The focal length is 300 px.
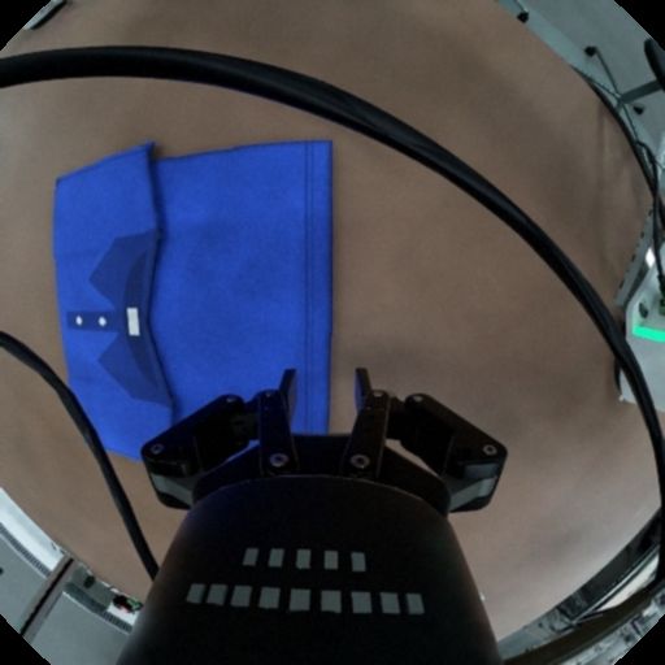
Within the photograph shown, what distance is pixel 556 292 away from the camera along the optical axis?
0.736 ft

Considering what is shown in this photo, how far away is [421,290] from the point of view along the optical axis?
0.741 ft

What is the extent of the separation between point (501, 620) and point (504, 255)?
2.760 ft

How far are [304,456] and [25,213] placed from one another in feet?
1.356

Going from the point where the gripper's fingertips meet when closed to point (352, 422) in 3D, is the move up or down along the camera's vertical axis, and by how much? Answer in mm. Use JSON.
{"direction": "down", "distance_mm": 47}

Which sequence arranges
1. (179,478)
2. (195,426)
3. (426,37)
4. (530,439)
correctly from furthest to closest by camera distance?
(530,439)
(426,37)
(195,426)
(179,478)

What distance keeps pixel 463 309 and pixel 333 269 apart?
0.110m

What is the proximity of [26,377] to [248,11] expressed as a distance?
0.504 meters

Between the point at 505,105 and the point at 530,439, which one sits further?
the point at 530,439

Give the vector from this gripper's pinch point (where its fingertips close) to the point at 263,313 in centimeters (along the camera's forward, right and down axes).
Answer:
(3.7, -4.9, -4.6)

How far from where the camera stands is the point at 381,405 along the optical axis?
5.07 inches

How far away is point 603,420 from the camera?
0.260 metres

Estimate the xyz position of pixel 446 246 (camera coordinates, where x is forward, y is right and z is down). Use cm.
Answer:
(21.7, 8.9, -6.8)

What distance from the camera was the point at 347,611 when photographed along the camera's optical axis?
2.6 centimetres

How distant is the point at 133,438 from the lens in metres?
0.247

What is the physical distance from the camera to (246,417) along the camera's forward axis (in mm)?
133

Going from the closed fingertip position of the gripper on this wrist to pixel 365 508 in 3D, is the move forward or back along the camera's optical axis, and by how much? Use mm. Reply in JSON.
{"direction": "back", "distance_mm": 143}

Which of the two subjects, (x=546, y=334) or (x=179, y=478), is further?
(x=546, y=334)

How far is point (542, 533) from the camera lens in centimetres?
30.8

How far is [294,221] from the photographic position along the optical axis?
209mm

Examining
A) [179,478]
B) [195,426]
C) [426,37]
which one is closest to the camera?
[179,478]

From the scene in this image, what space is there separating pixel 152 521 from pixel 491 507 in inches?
17.21

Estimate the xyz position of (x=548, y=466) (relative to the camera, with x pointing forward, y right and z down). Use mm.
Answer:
(273, 263, 164)

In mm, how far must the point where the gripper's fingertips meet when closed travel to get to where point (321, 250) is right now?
95

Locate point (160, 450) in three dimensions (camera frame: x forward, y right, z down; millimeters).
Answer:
(91, -62, 43)

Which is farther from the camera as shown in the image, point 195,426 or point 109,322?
point 109,322

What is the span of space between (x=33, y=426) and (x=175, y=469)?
17.26 inches
